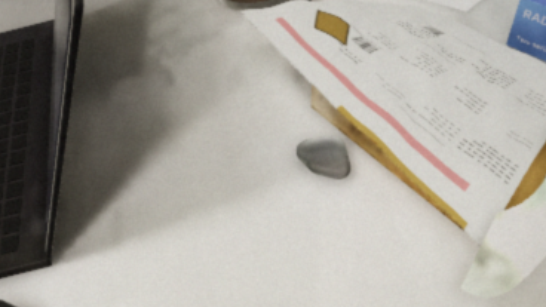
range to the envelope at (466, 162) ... 40.4 centimeters
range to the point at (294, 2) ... 50.5 centimeters
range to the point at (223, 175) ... 47.1 centimeters
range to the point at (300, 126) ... 49.8 centimeters
